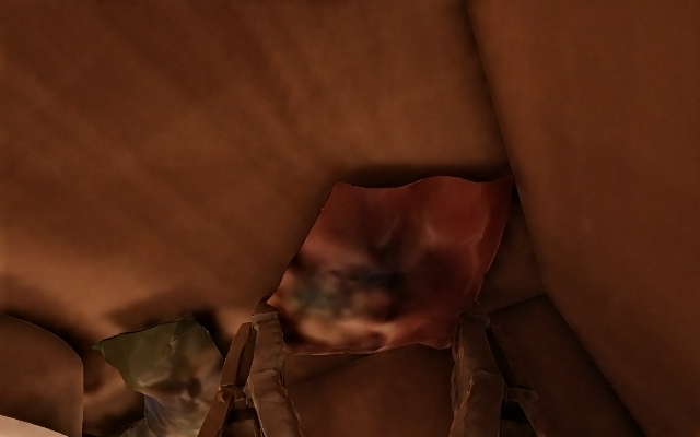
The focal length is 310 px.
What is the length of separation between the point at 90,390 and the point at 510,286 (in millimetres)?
249

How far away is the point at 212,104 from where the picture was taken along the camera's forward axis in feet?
0.288

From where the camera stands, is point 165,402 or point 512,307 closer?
point 165,402

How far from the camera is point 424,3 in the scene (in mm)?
77

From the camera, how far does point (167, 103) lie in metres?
0.087

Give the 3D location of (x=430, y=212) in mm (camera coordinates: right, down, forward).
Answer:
(27, -2, 103)

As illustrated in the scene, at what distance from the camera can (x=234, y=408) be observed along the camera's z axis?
0.093 meters

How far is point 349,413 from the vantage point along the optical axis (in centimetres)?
17.0

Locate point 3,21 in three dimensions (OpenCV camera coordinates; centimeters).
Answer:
(-8.1, -4.6, 7.2)

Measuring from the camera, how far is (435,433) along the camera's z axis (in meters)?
0.144

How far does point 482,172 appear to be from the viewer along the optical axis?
0.360 feet

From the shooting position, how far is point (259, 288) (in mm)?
140

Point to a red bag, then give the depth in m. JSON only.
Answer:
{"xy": [421, 238], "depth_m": 0.105}

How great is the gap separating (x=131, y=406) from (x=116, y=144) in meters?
0.199

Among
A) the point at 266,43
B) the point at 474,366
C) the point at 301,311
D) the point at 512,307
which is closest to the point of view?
the point at 266,43

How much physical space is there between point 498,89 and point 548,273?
0.294ft

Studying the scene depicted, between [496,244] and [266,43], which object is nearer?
[266,43]

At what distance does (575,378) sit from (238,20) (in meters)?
0.179
